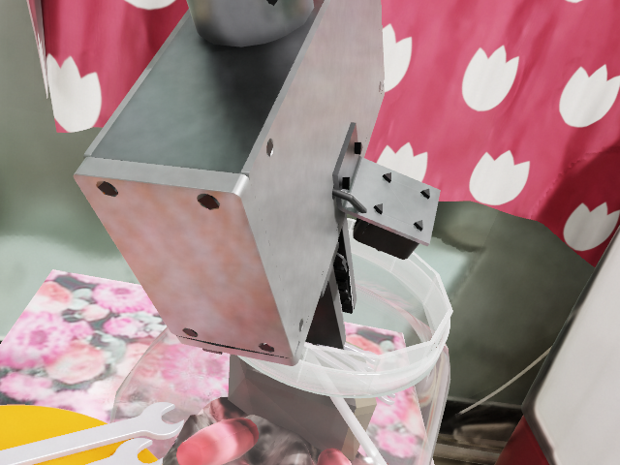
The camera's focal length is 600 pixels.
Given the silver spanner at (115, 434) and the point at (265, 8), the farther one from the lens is the silver spanner at (115, 434).
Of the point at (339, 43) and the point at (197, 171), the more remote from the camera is the point at (339, 43).
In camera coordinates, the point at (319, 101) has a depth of 0.177 meters.
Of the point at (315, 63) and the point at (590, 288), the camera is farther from the point at (590, 288).
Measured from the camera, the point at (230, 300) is 0.169 meters away.
